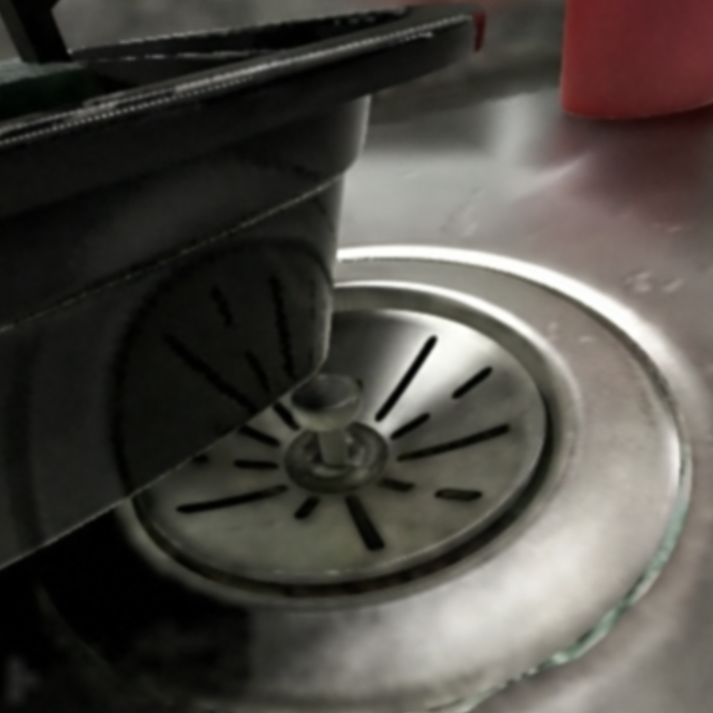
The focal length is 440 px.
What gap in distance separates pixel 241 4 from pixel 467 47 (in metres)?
0.295

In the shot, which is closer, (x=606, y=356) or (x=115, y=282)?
(x=115, y=282)

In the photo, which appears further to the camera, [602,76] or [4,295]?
[602,76]

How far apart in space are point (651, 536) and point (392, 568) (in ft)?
0.107

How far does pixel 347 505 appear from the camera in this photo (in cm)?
8.4

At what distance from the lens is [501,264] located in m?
0.121

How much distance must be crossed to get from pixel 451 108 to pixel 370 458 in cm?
21.7

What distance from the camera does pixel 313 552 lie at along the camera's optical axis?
0.211ft

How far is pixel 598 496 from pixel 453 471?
26 millimetres

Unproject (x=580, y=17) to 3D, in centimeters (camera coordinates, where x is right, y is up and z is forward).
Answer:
(7.5, 11.2, 19.1)

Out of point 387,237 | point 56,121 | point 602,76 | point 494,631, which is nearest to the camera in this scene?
point 56,121

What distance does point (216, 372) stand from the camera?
6.1 centimetres

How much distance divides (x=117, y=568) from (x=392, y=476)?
0.179ft

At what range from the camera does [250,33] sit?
0.103 metres

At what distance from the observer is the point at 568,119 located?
0.689 feet

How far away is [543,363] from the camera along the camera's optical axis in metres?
0.091

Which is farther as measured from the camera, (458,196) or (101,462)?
(458,196)

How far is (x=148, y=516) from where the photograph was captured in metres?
0.068

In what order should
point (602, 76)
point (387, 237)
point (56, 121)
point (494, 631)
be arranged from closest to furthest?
point (56, 121)
point (494, 631)
point (387, 237)
point (602, 76)

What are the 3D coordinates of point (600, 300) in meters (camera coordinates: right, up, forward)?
(0.049, 0.009, 0.102)

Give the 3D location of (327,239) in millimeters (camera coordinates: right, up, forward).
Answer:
(-5, 15, 68)

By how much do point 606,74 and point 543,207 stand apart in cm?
8.0

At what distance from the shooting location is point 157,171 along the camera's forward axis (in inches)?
1.58
